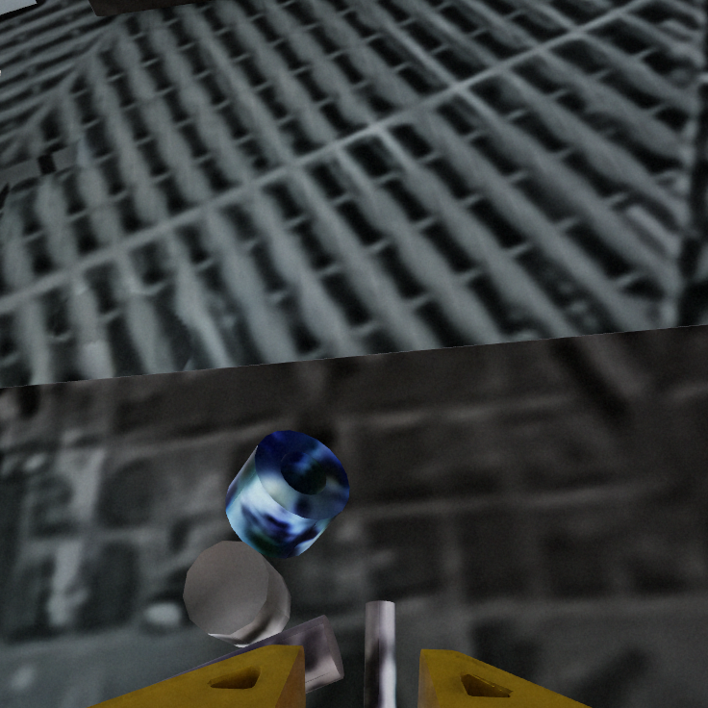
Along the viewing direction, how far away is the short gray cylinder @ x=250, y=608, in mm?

90

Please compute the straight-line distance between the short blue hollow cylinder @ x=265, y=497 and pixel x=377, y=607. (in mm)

26

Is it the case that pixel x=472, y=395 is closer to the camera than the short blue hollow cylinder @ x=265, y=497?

No

